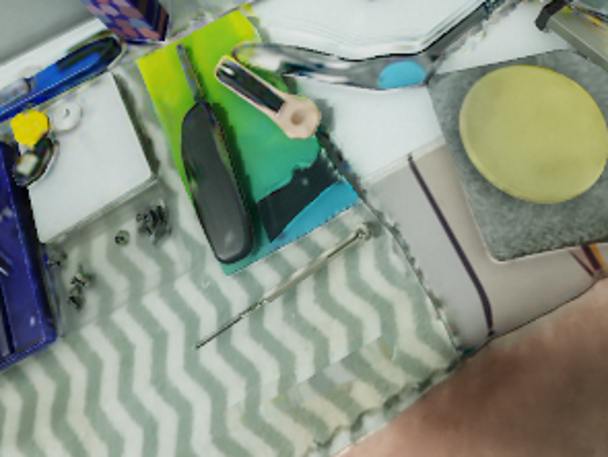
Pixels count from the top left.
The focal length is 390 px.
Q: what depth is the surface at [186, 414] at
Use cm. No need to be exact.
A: 20 centimetres
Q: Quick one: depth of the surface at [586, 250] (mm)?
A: 182 millimetres
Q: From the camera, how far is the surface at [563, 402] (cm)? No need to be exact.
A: 17 centimetres
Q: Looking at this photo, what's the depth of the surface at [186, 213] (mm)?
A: 220 millimetres
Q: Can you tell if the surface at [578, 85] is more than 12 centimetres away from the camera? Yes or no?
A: yes
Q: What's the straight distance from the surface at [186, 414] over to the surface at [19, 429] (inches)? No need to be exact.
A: 3 inches
